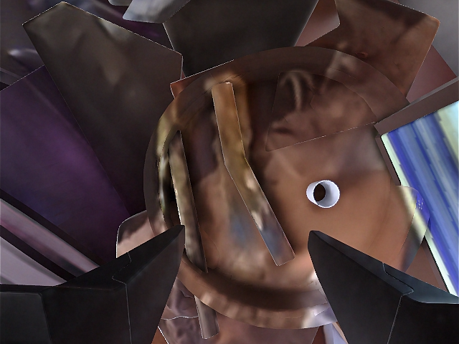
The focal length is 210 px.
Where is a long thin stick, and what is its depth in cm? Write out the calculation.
Pixel: (188, 201)
Endpoints: (172, 138), (198, 268)
Size in the image = √((198 − 172)² + (268 − 138)²) = 133 px
Actual size ≈ 10.8 cm
Depth = focal length × actual size / size in the image = 210 × 10.8 / 133 = 17.1 cm
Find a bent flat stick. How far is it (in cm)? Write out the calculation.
Pixel: (223, 96)
Endpoints: (214, 85), (280, 265)
Size in the image = √((280 − 214)² + (265 − 85)²) = 192 px
Actual size ≈ 15.6 cm
Depth = focal length × actual size / size in the image = 210 × 15.6 / 192 = 17.1 cm
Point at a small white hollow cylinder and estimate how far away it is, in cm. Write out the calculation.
Pixel: (331, 191)
Endpoints: (317, 204), (329, 180)
Size in the image = √((329 − 317)² + (204 − 180)²) = 27 px
Actual size ≈ 2.1 cm
Depth = focal length × actual size / size in the image = 210 × 2.1 / 27 = 16.3 cm
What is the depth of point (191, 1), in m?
0.324
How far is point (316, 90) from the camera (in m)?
0.176
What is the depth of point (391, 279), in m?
0.062
